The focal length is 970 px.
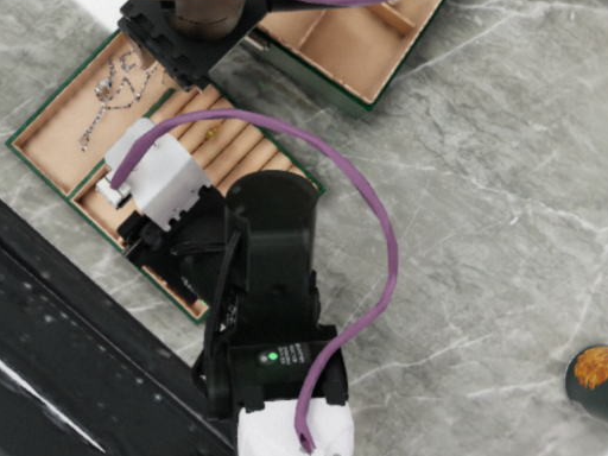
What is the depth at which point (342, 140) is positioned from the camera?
2.735ft

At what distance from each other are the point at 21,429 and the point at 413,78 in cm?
44.4

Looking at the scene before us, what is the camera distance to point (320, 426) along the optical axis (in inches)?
21.27

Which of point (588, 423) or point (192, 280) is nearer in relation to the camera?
point (192, 280)

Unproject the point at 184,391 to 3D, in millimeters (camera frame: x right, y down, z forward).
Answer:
(-102, 140, 823)

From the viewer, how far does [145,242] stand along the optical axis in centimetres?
67.9

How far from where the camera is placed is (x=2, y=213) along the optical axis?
0.80 metres

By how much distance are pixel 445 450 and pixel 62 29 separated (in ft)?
1.59

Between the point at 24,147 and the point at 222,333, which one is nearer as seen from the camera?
the point at 222,333

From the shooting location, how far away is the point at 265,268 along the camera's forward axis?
1.911 feet

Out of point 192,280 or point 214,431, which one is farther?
point 214,431

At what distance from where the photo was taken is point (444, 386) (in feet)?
2.77

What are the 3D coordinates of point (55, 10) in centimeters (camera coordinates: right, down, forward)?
(-20.8, -18.2, 79.8)

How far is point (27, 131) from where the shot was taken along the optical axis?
776mm

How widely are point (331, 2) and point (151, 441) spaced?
487 mm

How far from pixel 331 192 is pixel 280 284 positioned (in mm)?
251

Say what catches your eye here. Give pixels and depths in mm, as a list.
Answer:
- thin silver necklace (108, 83): 794 mm

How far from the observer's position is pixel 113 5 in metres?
0.81
